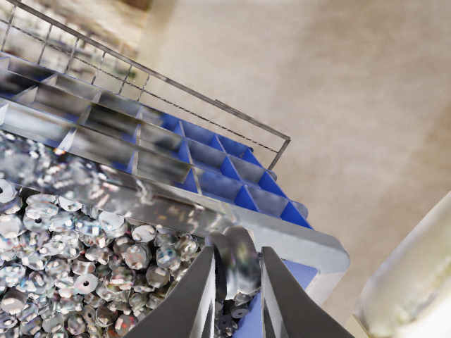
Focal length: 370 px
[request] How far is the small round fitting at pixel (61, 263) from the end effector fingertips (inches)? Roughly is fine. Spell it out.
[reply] ten inches
